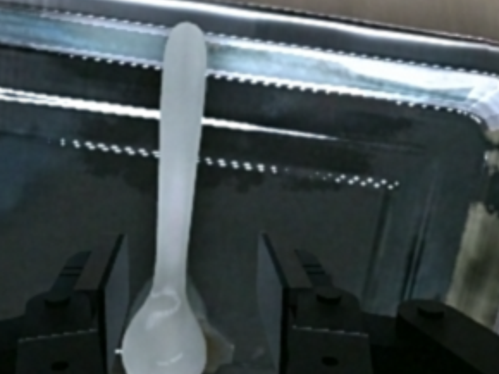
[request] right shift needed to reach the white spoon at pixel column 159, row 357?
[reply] no
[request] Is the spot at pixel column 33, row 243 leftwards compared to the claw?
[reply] yes
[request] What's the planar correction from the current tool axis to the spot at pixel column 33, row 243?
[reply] 2.3 inches to the left, 0.6 inches down
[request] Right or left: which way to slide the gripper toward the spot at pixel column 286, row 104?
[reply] right
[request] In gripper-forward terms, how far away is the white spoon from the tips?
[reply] around 1.7 inches
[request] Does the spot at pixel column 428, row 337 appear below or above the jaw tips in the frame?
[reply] below
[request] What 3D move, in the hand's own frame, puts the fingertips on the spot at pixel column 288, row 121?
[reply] 1.4 inches to the right, 1.2 inches up, 2.4 inches forward
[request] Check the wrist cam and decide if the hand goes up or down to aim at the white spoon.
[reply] down
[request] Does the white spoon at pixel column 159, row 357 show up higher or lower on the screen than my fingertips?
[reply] lower
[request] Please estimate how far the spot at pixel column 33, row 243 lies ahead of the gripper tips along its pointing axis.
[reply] around 2.4 inches
